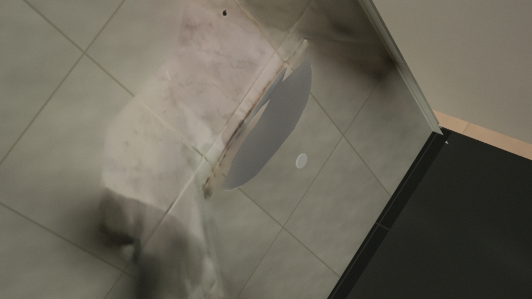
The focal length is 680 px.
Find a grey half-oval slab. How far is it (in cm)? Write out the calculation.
Location: (287, 119)
Endpoints: (223, 189), (311, 66)
Span in the image = √((311 − 223)² + (189 − 66)²) = 151 px
Actual span ≈ 38.5 cm
Distance = focal length × actual span / span in the image = 680 × 38.5 / 151 = 173.4 cm
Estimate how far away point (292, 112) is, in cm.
173.0
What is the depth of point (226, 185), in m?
1.652
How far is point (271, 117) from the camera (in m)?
1.683
